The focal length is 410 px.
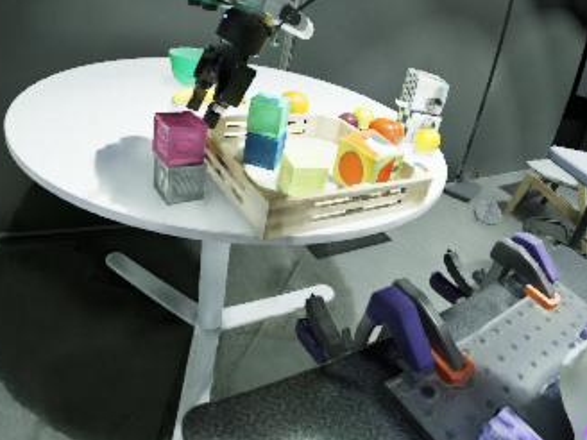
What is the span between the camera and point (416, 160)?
0.819m

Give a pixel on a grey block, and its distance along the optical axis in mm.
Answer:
(188, 185), 514 mm

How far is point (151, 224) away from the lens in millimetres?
478

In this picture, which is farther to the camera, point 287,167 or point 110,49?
point 110,49

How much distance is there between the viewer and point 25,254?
1325 mm

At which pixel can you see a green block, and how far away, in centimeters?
(272, 118), 60.0 centimeters

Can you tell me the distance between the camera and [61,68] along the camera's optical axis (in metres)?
1.132

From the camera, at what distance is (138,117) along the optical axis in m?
0.742

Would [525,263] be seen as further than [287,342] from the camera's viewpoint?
No

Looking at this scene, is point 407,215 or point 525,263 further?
point 407,215

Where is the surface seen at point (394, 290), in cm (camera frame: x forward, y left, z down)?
(32.0, -8.1, 5.8)

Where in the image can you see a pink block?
[181,129]

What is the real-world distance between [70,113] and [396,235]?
1.627 metres

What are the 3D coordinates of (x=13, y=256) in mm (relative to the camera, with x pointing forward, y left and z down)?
(1296, 1061, 172)

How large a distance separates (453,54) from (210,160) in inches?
73.84

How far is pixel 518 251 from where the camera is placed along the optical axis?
0.416m

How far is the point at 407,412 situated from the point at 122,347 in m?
1.076

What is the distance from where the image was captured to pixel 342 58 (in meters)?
1.626

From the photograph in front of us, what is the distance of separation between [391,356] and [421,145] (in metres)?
0.603

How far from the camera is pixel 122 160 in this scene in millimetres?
585
